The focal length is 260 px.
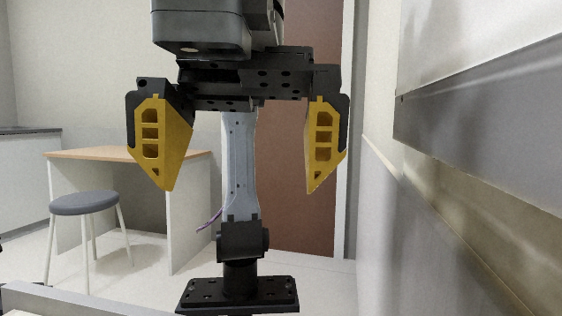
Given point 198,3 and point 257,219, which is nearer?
point 198,3

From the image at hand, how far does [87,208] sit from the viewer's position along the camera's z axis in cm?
152.8

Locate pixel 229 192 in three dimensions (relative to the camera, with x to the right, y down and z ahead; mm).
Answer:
(-86, 57, 441)

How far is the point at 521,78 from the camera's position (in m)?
0.08

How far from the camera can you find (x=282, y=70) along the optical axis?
0.17 m

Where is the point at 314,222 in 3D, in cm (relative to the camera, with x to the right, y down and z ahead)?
(24.3, 47.6, 196.8)

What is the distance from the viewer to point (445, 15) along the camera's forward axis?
149mm

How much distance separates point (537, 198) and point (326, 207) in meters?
1.90

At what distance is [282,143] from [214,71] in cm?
173.6

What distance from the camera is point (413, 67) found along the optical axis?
0.22m

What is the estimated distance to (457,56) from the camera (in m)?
0.13

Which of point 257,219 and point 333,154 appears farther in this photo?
point 257,219

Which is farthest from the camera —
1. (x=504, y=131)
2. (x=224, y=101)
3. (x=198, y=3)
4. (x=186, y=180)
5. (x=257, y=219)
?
(x=186, y=180)

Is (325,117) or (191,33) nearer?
(191,33)

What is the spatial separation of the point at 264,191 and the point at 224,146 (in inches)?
18.07

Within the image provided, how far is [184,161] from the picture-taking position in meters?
1.78

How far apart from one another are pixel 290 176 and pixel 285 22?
1092 mm

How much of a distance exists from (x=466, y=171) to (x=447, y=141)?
0.03 meters

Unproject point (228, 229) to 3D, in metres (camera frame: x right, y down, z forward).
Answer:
(-0.084, 0.113, 0.430)

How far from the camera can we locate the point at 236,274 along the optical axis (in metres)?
0.46

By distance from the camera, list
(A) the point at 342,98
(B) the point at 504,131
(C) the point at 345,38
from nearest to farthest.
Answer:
(B) the point at 504,131 < (A) the point at 342,98 < (C) the point at 345,38

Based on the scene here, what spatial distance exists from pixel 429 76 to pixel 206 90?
165 millimetres

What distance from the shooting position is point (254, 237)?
0.44 m
